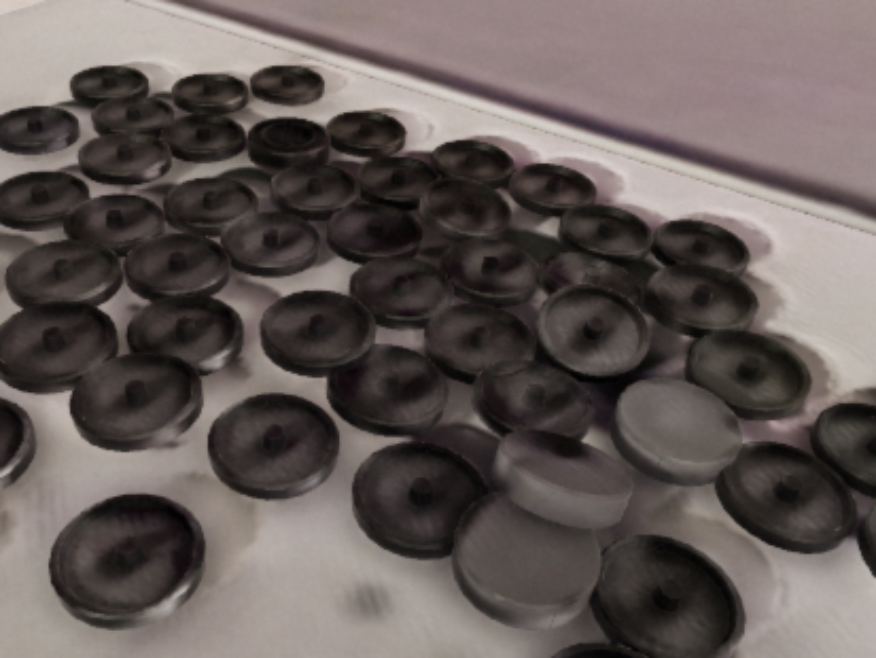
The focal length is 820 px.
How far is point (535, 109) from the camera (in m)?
0.399
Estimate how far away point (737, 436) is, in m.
0.222
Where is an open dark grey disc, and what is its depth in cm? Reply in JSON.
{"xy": [580, 327], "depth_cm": 25.5}
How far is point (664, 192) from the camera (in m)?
0.339
